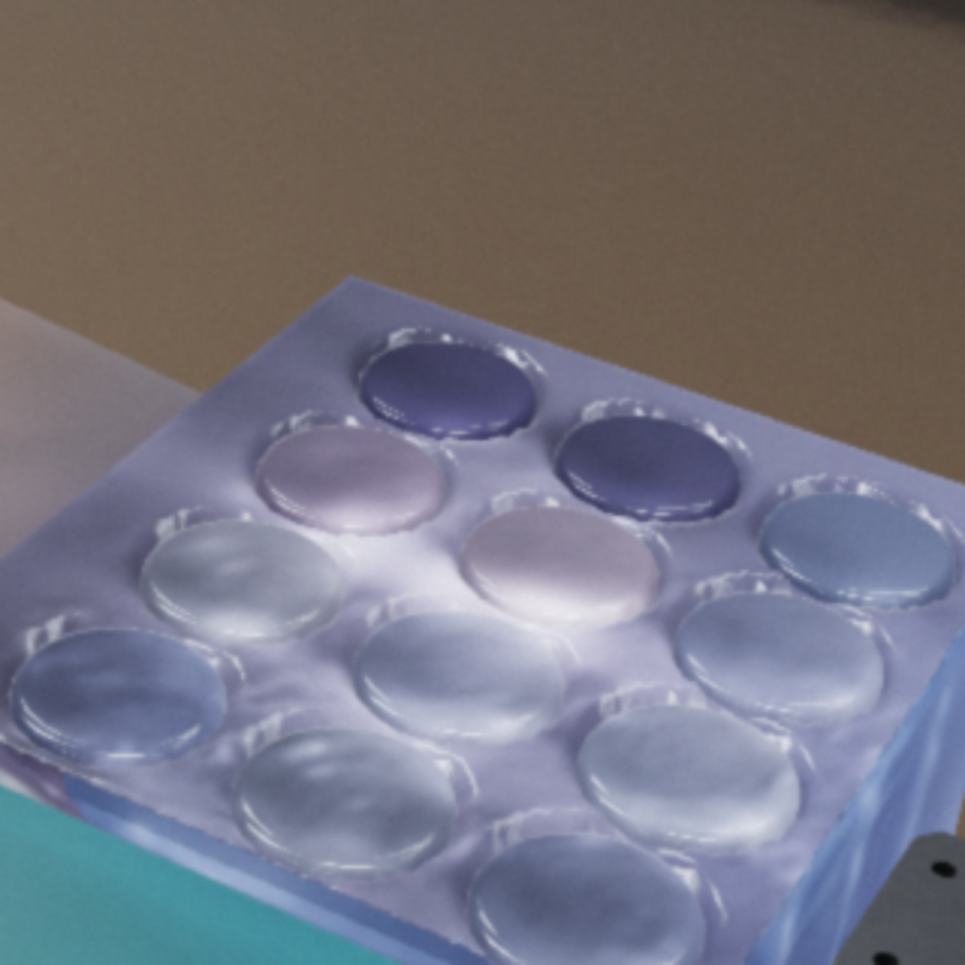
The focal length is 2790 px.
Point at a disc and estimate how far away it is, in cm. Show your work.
Pixel: (746, 637)
Edges: (676, 640), (882, 674)
Size in the image = sqrt((882 - 676)^2 + (674 - 640)^2) = 209 px
Physical size: about 6.0 cm
Depth = focal length * physical size / size in the image = 2790 * 6.0 / 209 = 80.1 cm
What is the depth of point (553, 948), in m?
0.701
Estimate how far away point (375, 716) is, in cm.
78.9
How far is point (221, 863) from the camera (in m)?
0.740
